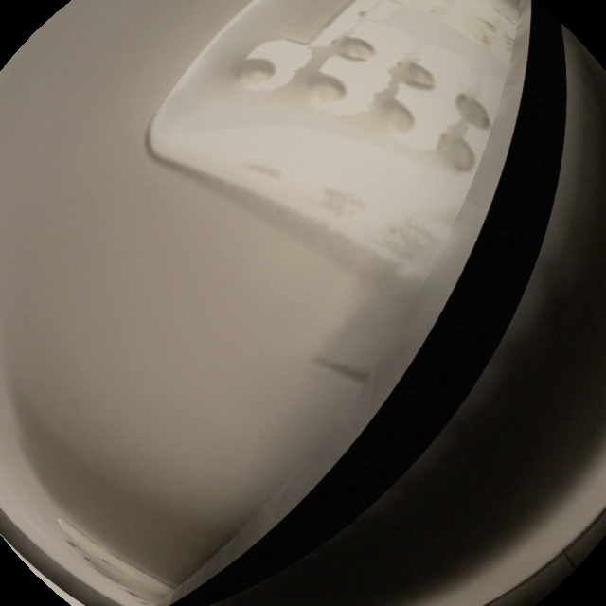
Prompt: Estimate the distance from the camera to point (422, 355). Report lengths in cm.
Response: 6.4 cm

Prompt: How far off is point (392, 482) from whoever took this picture, in cm?
Response: 7.2 cm

Prompt: Camera-to-point (507, 310) range, in cm?
Response: 6.1 cm

Prompt: Looking at this photo, what's the depth of point (337, 493), in cm?
Response: 7.3 cm

Prompt: what depth is point (370, 490) at
Report lengths in cm.
Response: 7.2 cm

Prompt: Give me the depth of point (285, 522). Report lengths in cm.
Response: 7.7 cm

Prompt: Please estimate how far point (422, 355) lies from point (370, 490). Report lengths in cm.
Response: 5.2 cm

